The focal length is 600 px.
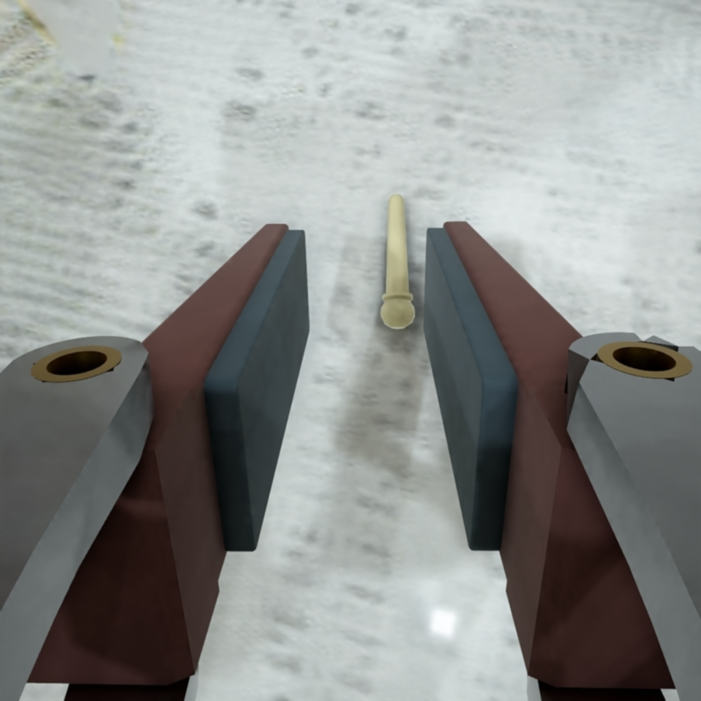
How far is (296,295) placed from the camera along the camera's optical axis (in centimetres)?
9.4

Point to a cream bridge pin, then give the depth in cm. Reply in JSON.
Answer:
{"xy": [401, 317], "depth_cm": 12.7}

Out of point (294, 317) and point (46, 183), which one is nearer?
point (294, 317)

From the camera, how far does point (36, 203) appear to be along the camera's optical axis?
0.140 meters

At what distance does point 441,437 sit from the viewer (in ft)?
0.430

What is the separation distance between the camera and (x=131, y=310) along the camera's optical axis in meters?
0.137

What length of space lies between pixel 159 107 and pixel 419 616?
12.8cm

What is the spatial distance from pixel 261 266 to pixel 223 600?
8.1 centimetres

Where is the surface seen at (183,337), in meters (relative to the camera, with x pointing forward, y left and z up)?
(0.060, 0.016, 0.001)

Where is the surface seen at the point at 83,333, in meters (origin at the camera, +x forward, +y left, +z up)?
(0.137, 0.060, 0.004)

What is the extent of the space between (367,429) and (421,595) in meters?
0.037

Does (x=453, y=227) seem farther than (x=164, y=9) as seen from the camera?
No

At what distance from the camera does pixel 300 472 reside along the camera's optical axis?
0.431ft

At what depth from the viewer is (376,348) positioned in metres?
0.134

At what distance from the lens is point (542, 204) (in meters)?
0.135

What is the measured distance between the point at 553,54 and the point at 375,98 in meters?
0.042

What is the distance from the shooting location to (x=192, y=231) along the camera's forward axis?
0.138m
